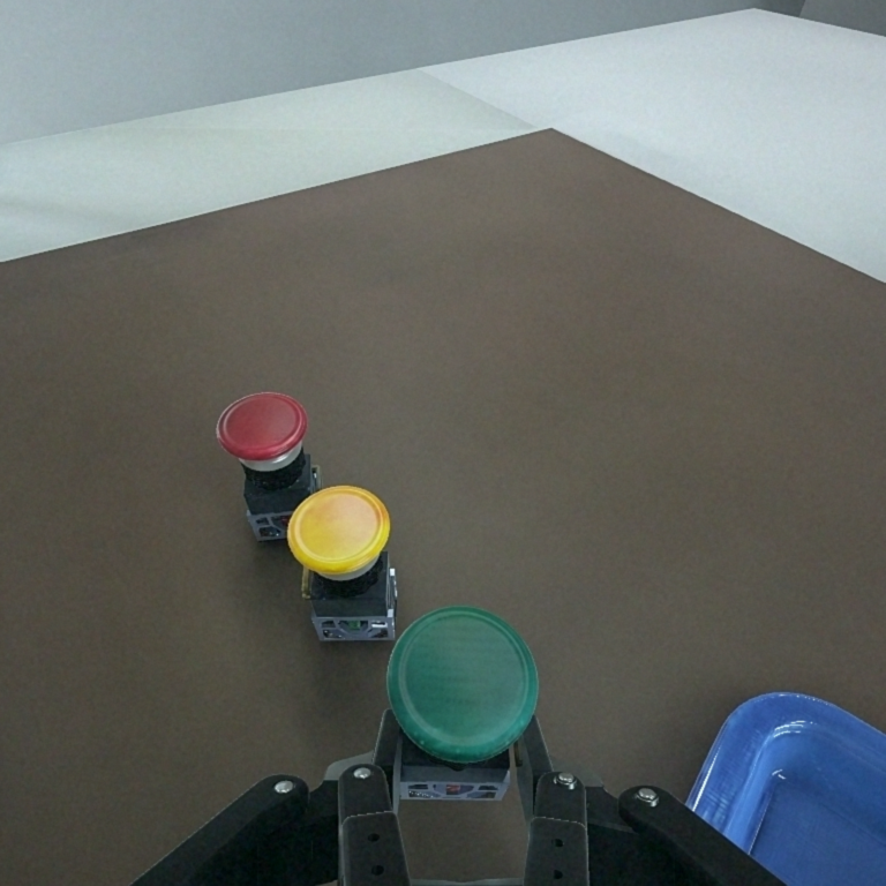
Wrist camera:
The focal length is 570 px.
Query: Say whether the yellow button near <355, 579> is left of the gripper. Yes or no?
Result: yes
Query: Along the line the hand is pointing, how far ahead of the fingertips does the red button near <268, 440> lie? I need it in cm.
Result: approximately 5.6 cm
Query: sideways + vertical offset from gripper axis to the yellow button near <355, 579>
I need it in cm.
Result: left by 3.9 cm and up by 4.6 cm
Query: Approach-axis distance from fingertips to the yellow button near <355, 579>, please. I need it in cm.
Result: approximately 3.0 cm
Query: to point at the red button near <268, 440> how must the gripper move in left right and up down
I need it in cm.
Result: left by 8.1 cm and up by 10.0 cm
